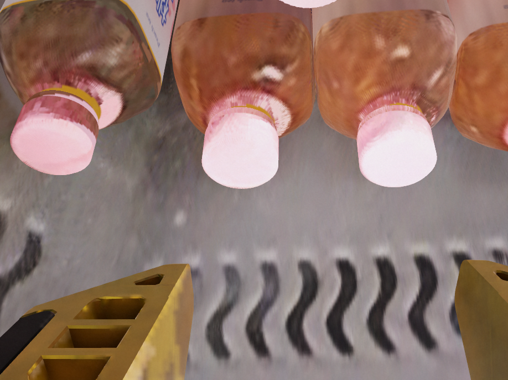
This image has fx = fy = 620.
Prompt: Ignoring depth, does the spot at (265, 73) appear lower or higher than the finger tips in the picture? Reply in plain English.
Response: The spot at (265, 73) is higher in the picture.

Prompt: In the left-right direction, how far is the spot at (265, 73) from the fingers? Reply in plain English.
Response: To be in line with the spot at (265, 73), the fingertips should slide 0.019 m left.

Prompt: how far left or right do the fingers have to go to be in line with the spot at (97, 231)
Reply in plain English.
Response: The TCP must translate sideways to align with the spot at (97, 231), by 0.123 m left.

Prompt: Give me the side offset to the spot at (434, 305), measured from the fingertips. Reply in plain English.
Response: To be in line with the spot at (434, 305), the fingertips should slide 0.072 m right.

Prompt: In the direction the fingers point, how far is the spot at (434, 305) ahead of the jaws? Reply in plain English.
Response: In the pointing direction, the distance still to close between the jaws and the spot at (434, 305) is 0.136 m.

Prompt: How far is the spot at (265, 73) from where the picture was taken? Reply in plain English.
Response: The spot at (265, 73) lies at roughly 0.314 m from the camera.

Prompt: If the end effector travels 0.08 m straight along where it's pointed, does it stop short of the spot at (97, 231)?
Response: Yep.

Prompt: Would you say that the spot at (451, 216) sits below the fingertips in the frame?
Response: Nope.

